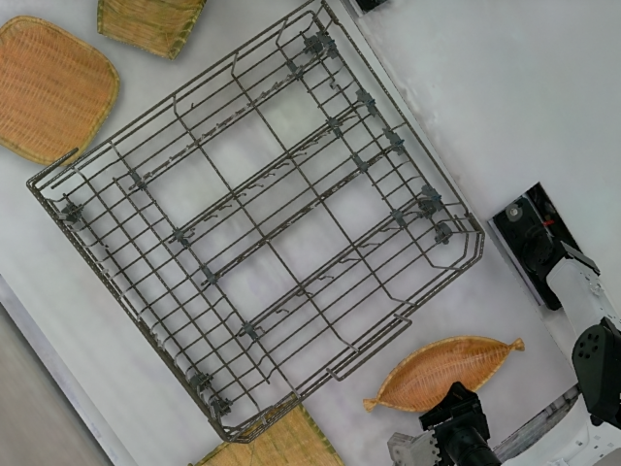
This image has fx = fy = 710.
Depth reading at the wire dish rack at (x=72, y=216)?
Maybe 1084 millimetres.
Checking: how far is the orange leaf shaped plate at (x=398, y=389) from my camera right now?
That's 1188 millimetres.
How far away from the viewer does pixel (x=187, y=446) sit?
I'd say 1147 millimetres.
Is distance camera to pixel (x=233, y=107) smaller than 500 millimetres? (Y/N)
N
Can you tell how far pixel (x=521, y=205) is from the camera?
Around 1238 millimetres.
